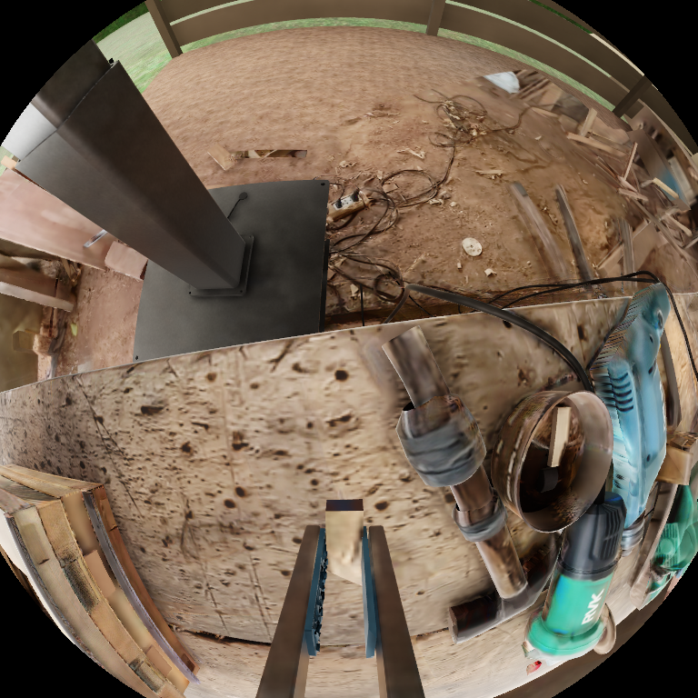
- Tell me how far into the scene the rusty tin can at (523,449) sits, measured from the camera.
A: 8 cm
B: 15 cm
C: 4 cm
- B
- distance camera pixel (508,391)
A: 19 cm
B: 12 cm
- A
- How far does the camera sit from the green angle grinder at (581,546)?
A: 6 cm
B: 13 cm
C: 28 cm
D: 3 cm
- B
